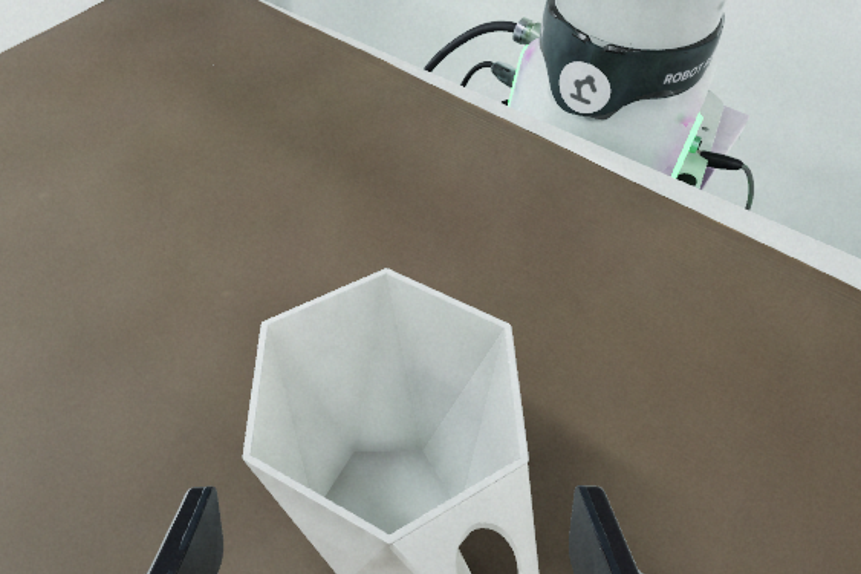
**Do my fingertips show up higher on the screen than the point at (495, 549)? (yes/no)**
yes

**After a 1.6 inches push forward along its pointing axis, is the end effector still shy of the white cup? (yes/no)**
yes

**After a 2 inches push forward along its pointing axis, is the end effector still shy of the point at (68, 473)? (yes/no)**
yes

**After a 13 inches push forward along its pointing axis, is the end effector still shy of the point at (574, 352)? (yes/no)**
no

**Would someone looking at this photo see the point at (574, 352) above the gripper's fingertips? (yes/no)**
yes

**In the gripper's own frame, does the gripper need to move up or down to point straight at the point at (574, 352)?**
down

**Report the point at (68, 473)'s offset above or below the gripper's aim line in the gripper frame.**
down: 2.6 inches

